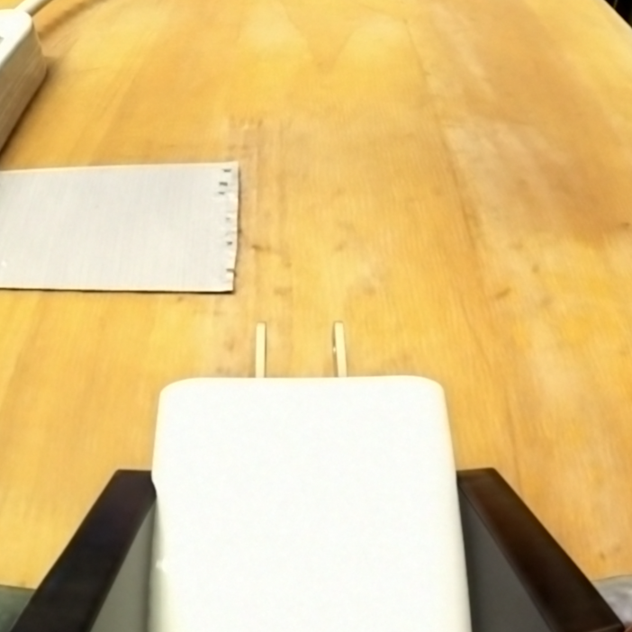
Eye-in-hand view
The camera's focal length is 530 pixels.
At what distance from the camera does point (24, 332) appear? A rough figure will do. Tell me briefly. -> About 12 cm.
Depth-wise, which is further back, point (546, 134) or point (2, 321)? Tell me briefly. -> Point (546, 134) is the more distant one.
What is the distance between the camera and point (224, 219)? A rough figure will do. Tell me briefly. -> The depth is 14 cm.
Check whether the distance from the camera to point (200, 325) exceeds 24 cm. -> no
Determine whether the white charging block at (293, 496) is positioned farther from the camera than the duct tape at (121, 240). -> no
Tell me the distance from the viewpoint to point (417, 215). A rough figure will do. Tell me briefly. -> Roughly 15 cm from the viewpoint.
